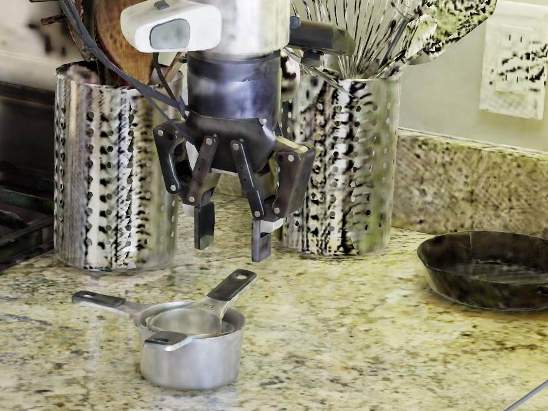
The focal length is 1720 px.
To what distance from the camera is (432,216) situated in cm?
177.5

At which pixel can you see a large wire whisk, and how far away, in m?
(359, 74), 1.699 m

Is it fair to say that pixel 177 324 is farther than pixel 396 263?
No

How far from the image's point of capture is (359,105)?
5.407 feet

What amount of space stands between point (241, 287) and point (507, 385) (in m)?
0.23

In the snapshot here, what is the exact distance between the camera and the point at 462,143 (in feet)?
5.74

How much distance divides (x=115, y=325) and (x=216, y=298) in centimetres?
11.9

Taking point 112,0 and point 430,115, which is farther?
point 430,115

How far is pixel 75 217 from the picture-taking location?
1.61m

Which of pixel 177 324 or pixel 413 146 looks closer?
pixel 177 324

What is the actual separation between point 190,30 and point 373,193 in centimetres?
41.8

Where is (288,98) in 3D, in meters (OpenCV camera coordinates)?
(0.013, -0.097, 1.564)

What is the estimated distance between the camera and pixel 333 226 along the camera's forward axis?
173.5 centimetres

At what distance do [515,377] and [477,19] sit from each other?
387 mm

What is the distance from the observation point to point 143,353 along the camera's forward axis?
135.9 centimetres

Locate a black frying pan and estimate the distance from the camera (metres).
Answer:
(545, 283), 1.548 metres

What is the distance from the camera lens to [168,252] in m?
1.64

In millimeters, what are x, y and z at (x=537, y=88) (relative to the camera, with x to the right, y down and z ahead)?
(262, -116, 1713)

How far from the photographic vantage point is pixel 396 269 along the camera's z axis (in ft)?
5.47
